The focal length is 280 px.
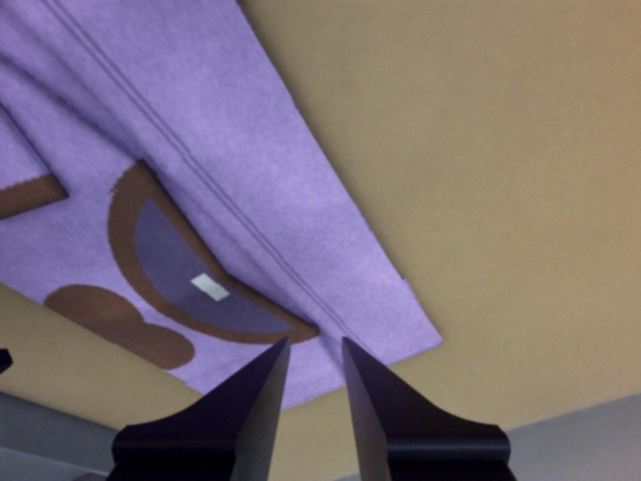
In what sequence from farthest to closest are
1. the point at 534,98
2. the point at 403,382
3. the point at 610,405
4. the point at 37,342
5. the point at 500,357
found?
the point at 610,405 → the point at 500,357 → the point at 37,342 → the point at 534,98 → the point at 403,382

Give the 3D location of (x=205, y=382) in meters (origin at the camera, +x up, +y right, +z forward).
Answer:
(-0.130, -0.105, 0.258)

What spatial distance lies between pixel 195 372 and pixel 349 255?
0.184 meters

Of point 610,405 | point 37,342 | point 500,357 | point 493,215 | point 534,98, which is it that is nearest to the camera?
point 534,98

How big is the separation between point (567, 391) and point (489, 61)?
385mm

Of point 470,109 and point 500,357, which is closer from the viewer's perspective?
point 470,109

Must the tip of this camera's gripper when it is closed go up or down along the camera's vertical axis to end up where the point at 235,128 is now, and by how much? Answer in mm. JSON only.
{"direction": "up", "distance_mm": 108}

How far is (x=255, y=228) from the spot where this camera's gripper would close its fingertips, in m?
0.074

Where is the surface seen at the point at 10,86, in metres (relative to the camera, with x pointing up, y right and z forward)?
(0.066, -0.133, 0.121)

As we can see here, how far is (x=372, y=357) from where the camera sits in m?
0.117

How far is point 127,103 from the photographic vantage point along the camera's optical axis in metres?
0.127

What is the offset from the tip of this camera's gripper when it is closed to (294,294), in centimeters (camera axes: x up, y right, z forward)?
(1.6, -1.6, 5.4)

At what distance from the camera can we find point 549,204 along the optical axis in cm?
17.9

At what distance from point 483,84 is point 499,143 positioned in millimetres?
34

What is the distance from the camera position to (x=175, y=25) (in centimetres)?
11.2

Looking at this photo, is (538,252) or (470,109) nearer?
(470,109)

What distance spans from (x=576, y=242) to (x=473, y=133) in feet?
0.403

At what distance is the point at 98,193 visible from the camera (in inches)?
5.94

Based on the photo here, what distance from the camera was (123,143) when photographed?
0.141 m

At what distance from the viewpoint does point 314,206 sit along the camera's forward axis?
0.162 metres

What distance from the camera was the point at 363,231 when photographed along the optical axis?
175 millimetres

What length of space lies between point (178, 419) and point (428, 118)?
6.33 inches

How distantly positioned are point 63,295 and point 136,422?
8.64 inches

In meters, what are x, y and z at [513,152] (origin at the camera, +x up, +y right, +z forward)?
(0.049, 0.108, 0.158)

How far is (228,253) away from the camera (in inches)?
7.22

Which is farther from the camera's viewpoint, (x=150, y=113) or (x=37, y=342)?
(x=37, y=342)

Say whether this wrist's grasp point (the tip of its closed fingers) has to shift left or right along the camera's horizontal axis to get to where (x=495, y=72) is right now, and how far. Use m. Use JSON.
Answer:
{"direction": "right", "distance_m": 0.086}
